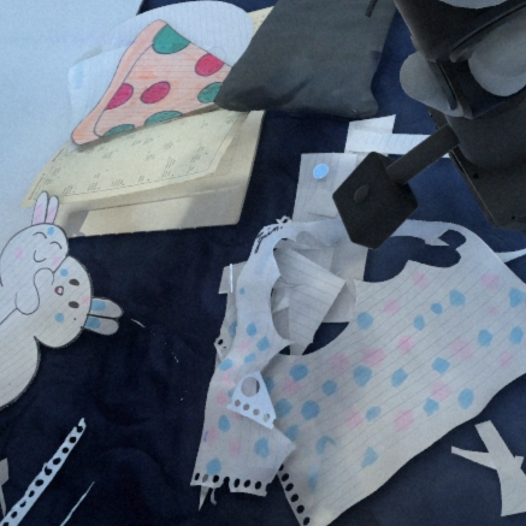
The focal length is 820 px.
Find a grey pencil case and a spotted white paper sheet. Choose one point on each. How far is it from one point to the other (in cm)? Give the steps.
Grey pencil case: pixel (279, 63), depth ≈ 71.1 cm
Spotted white paper sheet: pixel (478, 309), depth ≈ 55.9 cm
Offset across the image ≈ 24.2 cm
Depth offset = 71.1 - 55.9 = 15.2 cm
Distance = √(offset across the image² + depth offset²) = √(24.2² + 15.2²) = 28.6 cm
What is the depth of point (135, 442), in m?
0.62
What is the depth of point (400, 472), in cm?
52.5
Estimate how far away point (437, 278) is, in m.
0.58
